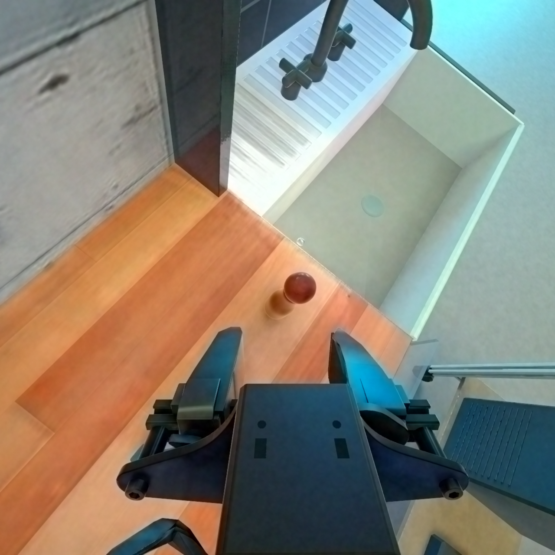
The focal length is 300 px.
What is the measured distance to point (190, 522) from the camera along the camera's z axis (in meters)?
0.183

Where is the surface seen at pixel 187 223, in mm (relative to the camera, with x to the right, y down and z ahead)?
(-71, -42, 236)

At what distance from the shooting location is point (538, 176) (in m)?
1.217

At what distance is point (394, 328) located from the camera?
254mm

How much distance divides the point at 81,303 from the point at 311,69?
0.967 feet

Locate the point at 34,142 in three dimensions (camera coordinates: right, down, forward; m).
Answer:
(-0.110, -0.061, 0.137)

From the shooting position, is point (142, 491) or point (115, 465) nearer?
point (142, 491)

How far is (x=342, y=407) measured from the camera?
2.74 inches

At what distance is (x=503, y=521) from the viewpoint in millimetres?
604

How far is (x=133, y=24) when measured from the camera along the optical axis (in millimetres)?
139

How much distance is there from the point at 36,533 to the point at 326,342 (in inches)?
8.02

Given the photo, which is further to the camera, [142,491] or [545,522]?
[545,522]

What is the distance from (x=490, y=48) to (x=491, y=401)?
1633 mm

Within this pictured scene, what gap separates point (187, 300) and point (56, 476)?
12.4cm

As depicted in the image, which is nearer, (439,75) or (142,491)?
(142,491)

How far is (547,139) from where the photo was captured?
1304 millimetres

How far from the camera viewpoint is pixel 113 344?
20.0cm
